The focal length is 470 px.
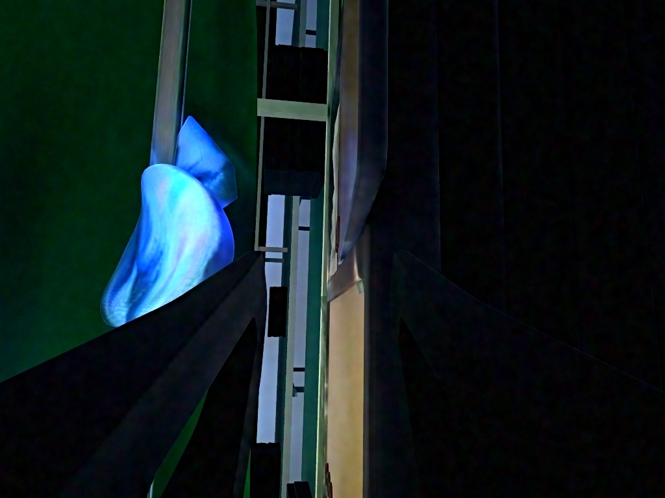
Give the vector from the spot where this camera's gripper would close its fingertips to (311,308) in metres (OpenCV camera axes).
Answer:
(-0.078, 0.217, 1.656)

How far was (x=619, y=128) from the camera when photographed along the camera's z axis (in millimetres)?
174

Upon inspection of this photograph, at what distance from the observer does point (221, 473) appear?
0.076 meters

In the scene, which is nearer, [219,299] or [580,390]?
[580,390]

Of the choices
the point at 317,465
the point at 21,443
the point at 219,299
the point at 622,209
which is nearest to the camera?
the point at 21,443

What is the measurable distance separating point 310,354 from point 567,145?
1592mm

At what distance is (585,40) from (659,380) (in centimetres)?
12.7

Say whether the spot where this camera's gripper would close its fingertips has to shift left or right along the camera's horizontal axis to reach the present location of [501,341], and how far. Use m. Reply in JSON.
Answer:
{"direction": "right", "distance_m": 0.019}

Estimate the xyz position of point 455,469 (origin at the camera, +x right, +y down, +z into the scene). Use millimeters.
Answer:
(20, 36, 76)

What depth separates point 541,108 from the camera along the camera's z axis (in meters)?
0.177

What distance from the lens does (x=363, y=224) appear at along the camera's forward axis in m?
0.174

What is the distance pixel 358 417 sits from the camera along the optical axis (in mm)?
202

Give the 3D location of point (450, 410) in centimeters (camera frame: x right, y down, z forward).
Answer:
(2.0, 2.8, 8.1)

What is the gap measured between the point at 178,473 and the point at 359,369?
0.134 meters

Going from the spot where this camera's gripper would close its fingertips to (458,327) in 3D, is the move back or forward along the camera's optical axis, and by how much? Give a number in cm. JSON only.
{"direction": "back", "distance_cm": 4.6}

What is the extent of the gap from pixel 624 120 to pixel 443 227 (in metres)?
0.081

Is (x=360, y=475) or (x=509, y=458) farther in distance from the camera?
(x=360, y=475)

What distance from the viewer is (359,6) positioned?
0.370 ft

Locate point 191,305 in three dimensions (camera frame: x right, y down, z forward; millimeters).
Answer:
(-19, 8, 63)

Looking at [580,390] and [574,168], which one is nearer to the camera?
[580,390]

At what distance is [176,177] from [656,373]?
1.304 ft

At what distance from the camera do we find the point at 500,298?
166 mm

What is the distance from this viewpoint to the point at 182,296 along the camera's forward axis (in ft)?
0.220

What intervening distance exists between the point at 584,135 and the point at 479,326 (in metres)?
0.148

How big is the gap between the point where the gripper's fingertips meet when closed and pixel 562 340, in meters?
0.105

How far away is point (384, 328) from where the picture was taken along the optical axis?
15.8 centimetres

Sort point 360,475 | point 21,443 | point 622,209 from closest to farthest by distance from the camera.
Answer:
point 21,443 < point 622,209 < point 360,475
